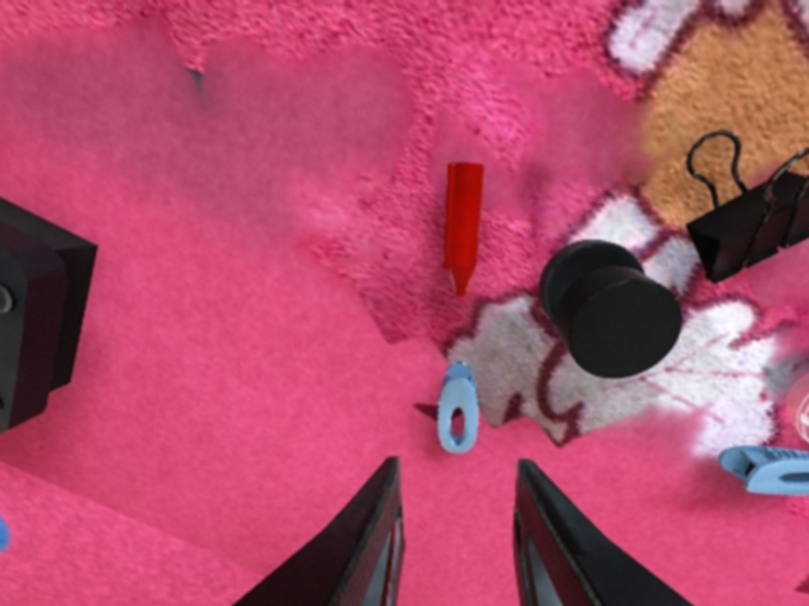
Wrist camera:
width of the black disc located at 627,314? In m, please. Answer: About 0.033 m
